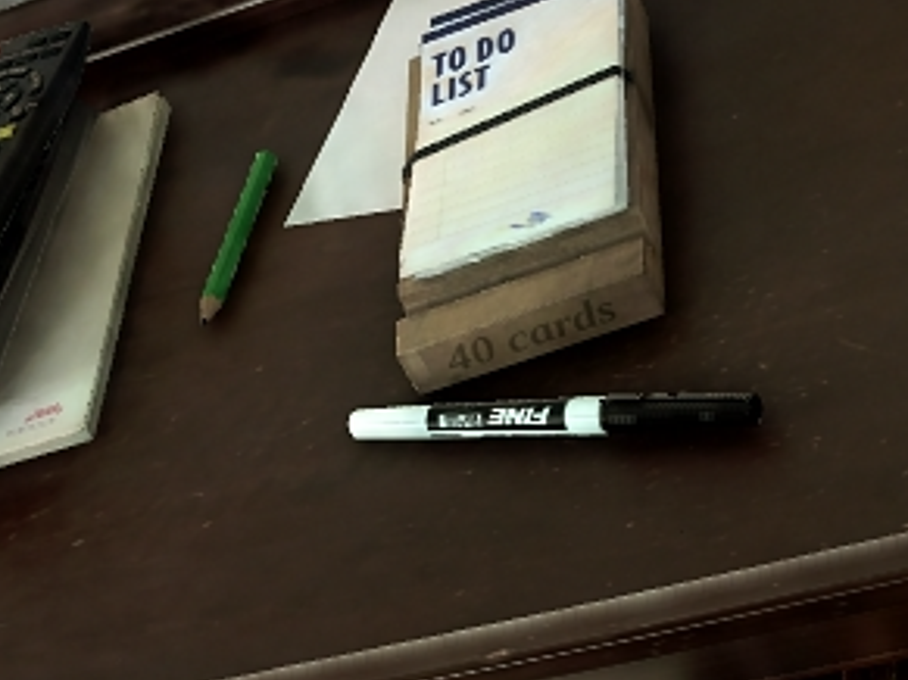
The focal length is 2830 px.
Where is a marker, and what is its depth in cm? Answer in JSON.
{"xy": [435, 425], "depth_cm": 85.1}
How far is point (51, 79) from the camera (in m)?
1.042
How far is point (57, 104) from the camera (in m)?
1.041
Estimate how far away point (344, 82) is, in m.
1.030
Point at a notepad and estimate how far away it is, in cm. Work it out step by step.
Pixel: (528, 110)
Endpoints: (403, 181), (657, 166)
Size in the image = √((657 - 403)² + (181 - 166)²) = 254 px
Physical size ≈ 8.6 cm
Distance = focal length × physical size / size in the image = 2830 × 8.6 / 254 = 95.8 cm
